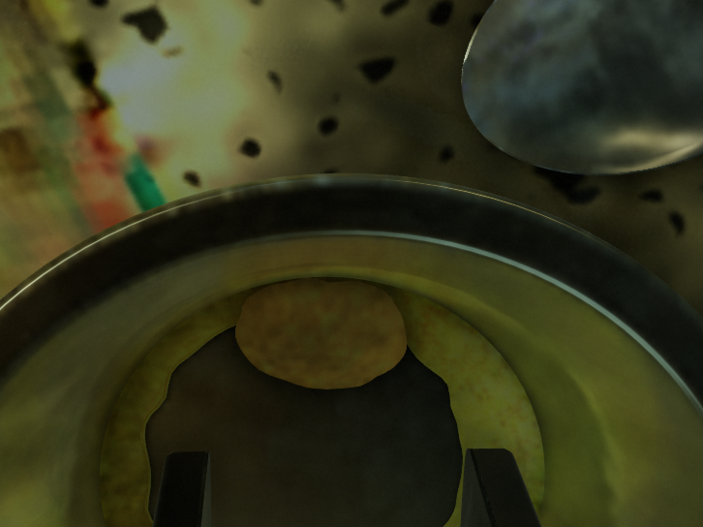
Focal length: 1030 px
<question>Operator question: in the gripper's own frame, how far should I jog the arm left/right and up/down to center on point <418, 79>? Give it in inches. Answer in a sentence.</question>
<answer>The sideways and vertical offset from the gripper's axis to point <418, 79> is 0.6in right and 2.5in up.</answer>
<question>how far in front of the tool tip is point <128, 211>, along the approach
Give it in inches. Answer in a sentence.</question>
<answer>Depth-wise, along the approach, point <128, 211> lies in front of the fingers by 1.4in.</answer>
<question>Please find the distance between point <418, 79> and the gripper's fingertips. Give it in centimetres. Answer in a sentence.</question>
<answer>Measured from the fingertips, point <418, 79> is 7.3cm away.</answer>
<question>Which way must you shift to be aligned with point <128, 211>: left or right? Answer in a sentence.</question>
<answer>Point <128, 211> lies to the gripper's left.</answer>
